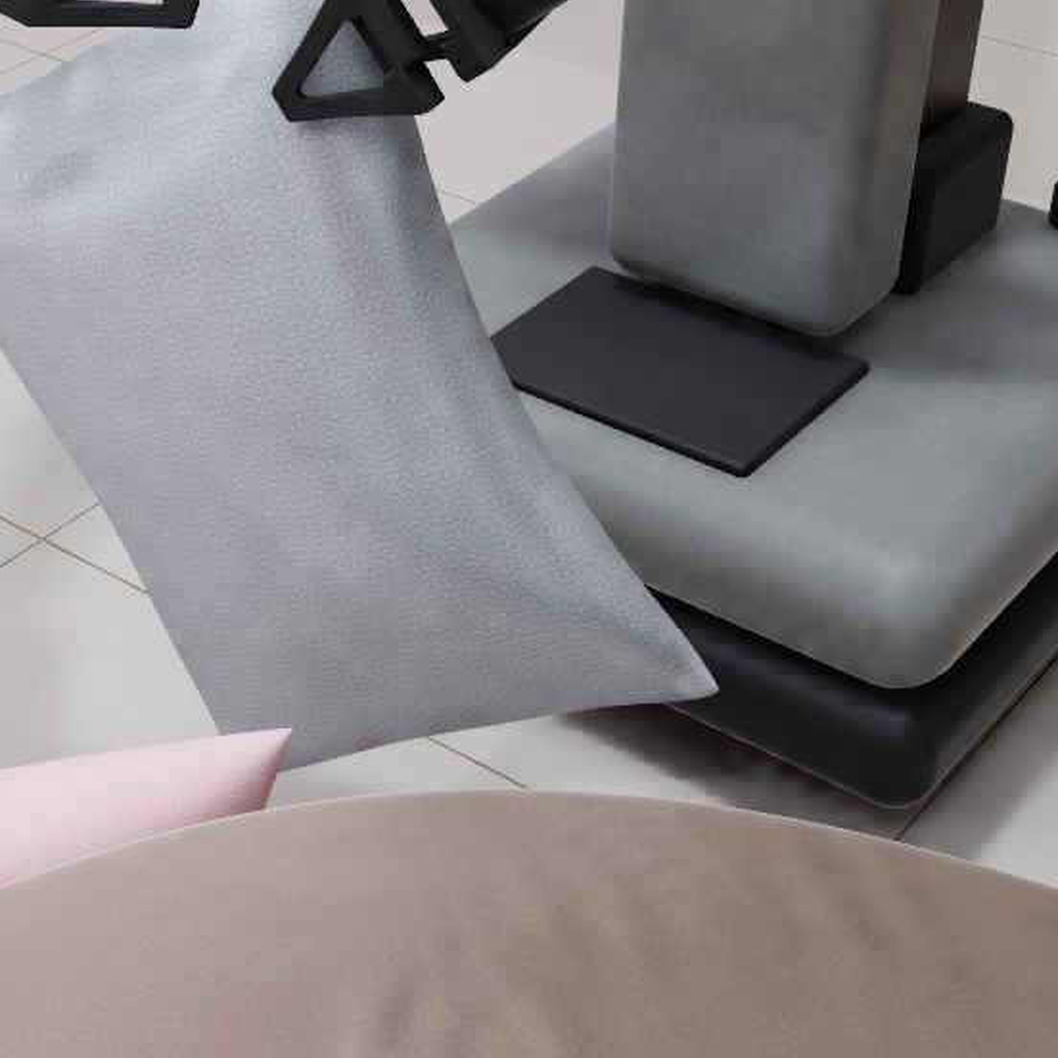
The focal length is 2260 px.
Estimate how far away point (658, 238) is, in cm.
139.4
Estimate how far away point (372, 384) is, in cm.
103.4
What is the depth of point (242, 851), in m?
0.714
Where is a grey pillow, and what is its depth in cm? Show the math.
Location: (401, 480)
Endpoints: (105, 40), (433, 735)
Size in pixels = √((433 - 105)² + (735 - 40)²) = 769 px
Real size ≈ 39.2 cm
Distance = focal length · real size / size in pixels = 2260 · 39.2 / 769 = 115.2 cm
